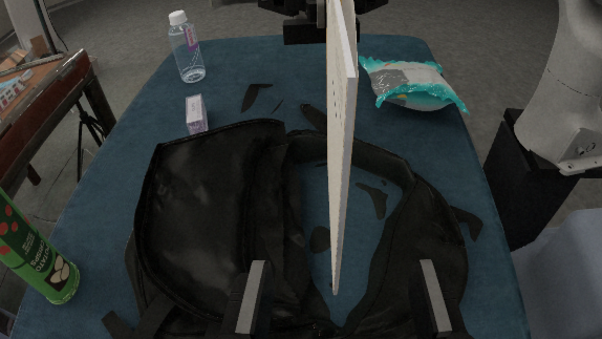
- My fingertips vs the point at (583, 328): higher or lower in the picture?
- Higher
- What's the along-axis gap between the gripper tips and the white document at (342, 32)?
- Approximately 0.035 metres
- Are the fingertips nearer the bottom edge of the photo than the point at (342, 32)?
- Yes
